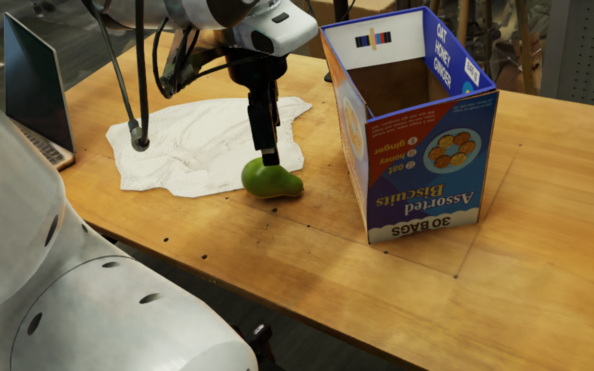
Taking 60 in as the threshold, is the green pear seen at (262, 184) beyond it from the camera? no
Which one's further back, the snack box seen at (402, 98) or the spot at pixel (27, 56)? the spot at pixel (27, 56)
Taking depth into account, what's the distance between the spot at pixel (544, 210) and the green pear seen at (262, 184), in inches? about 16.3 in
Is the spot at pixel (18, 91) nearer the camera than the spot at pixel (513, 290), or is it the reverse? the spot at pixel (513, 290)
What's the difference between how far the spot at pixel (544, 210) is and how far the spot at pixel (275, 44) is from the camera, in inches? about 7.7 in
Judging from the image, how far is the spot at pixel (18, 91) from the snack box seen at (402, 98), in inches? about 30.7 in
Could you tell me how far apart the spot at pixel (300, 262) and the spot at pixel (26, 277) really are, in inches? about 22.0 in
